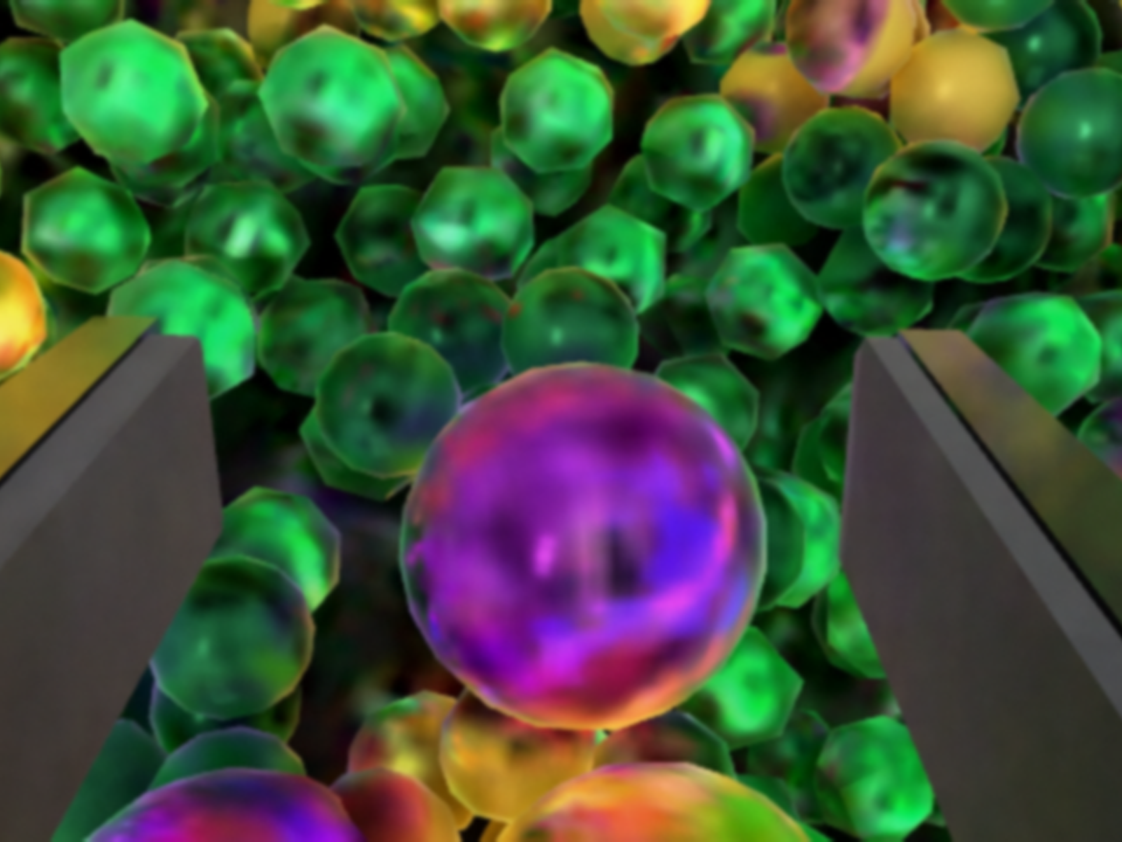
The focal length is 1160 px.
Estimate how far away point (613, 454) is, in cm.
8.3
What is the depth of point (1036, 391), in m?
0.118
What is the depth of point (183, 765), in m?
0.094
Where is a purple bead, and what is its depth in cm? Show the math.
Location: (604, 613)
Opposite edges: (400, 546), (766, 546)
Apparent span = 766 − 400 = 366 px
Physical span ≈ 2.8 cm
Distance from the camera = focal length × physical span ÷ apparent span = 1160 × 2.8 ÷ 366 = 8.9 cm
